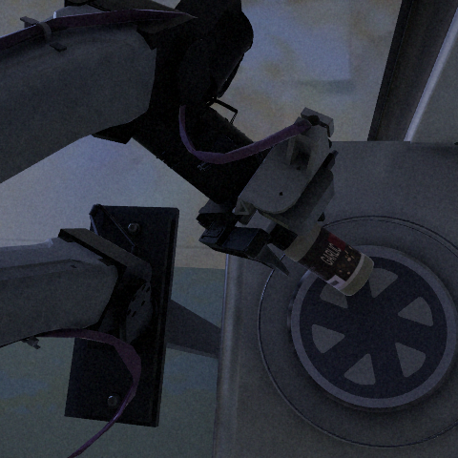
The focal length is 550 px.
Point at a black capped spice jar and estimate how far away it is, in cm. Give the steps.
Pixel: (353, 268)
Edges: (318, 276), (342, 240)
Size in pixels = √((342 - 318)² + (276 - 240)²) = 43 px
Actual size ≈ 3.9 cm
Depth = focal length · actual size / size in pixels = 550 · 3.9 / 43 = 49.9 cm
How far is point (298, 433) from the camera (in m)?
0.523
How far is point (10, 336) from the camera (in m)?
0.343
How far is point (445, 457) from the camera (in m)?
0.492
